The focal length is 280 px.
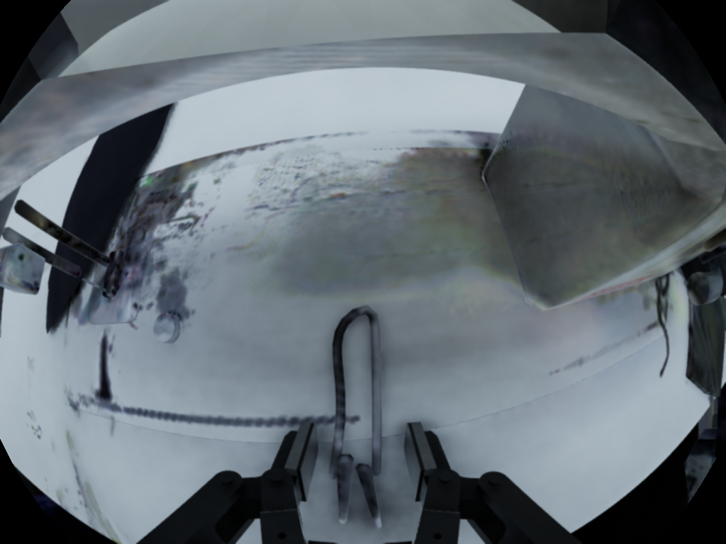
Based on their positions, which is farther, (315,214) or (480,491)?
(315,214)

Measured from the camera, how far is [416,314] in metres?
0.152

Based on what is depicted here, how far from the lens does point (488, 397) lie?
0.439ft

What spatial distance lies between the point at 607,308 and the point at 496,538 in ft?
0.593

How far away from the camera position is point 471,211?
0.581 ft

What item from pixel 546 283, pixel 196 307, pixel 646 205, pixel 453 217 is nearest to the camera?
pixel 646 205

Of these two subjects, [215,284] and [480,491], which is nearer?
[480,491]

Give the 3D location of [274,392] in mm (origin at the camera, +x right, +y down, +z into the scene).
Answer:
(-49, 66, 135)

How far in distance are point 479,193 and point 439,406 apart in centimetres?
14.7

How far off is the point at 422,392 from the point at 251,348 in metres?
0.098

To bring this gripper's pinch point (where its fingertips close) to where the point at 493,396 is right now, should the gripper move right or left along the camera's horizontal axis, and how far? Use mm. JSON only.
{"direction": "right", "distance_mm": 75}

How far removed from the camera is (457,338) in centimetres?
14.6

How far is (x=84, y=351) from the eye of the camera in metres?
0.135

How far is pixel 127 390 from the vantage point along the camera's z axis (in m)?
0.129

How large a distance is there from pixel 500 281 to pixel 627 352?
13.4cm

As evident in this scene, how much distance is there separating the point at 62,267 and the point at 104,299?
2.24 inches

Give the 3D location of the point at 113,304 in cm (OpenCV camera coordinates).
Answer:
(-19.2, 2.5, 15.0)

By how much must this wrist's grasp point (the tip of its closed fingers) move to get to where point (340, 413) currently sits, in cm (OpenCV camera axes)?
(-1.1, -1.2, 1.1)

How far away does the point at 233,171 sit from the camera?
19.1 centimetres

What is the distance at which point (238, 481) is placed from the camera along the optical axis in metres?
0.073

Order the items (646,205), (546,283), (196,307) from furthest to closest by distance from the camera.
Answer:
(196,307)
(546,283)
(646,205)

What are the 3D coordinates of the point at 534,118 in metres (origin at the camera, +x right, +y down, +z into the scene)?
(0.091, -0.081, 0.110)

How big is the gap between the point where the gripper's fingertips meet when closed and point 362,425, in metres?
0.012

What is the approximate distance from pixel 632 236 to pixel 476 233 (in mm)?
107

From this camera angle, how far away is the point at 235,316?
15.0 centimetres

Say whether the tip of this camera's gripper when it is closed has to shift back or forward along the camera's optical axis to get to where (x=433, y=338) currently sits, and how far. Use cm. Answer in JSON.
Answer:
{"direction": "forward", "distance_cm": 2.8}
